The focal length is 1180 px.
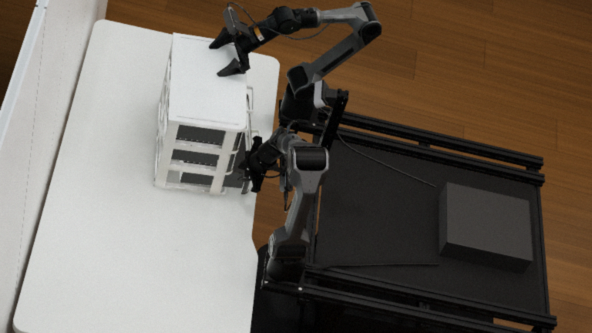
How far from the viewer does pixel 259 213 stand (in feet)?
14.19

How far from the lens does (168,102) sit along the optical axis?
10.840ft

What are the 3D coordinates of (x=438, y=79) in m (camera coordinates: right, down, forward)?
(0.613, -0.375, 5.039)

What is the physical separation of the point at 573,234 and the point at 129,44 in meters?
1.98

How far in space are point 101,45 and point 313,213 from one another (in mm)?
871

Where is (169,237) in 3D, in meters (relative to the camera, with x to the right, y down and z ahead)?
(-0.347, 0.194, 3.233)

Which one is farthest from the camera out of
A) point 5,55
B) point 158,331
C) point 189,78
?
point 5,55

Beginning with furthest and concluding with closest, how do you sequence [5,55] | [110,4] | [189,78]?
[110,4], [5,55], [189,78]

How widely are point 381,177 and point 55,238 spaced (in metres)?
0.99

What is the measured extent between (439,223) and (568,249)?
1.30 metres

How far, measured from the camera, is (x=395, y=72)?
16.402ft

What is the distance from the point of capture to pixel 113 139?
3.41m

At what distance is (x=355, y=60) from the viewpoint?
4990 mm

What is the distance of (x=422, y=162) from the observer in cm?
361.4

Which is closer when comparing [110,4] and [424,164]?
[424,164]

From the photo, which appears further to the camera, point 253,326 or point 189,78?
point 253,326

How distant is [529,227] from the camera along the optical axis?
11.313ft

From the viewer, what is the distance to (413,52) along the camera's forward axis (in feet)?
16.77

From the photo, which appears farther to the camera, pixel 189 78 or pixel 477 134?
pixel 477 134

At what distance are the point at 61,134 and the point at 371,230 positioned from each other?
0.95 metres

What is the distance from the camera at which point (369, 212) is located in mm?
3428

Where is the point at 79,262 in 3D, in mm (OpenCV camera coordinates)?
(-572, 254, 3110)

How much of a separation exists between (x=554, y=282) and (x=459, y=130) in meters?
0.78
